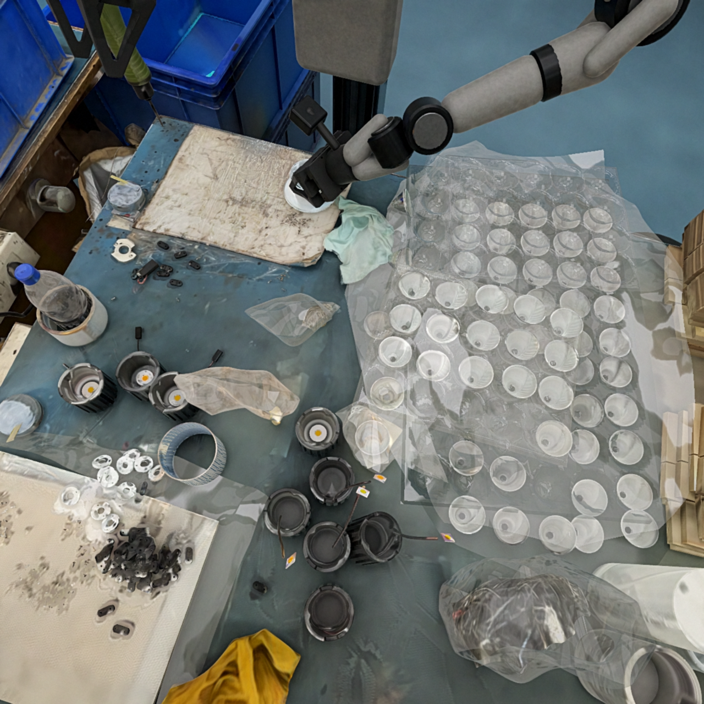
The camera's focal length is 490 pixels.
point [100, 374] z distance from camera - 0.70 metres
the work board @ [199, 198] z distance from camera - 0.88 metres
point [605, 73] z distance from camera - 0.62 metres
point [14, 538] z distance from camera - 0.66 metres
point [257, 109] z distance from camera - 1.32 metres
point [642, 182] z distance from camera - 1.86 metres
